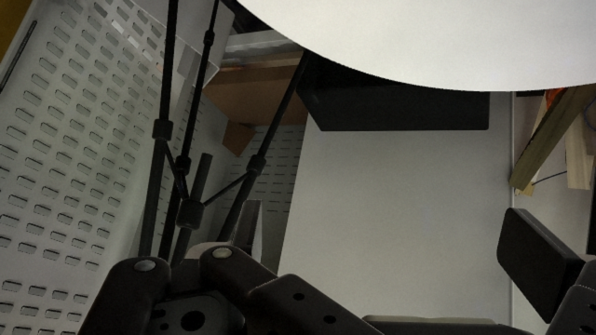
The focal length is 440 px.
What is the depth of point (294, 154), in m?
1.849
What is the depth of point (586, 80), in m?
0.492
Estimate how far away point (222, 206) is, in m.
1.882
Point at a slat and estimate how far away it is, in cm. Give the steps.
Pixel: (560, 116)
Edge pixels: (539, 124), (559, 139)
Apparent size = sqrt((559 - 539)**2 + (139 - 124)**2) = 25 px
Real size ~ 6.2 cm
Distance = focal length * real size / apparent size = 440 * 6.2 / 25 = 109.1 cm
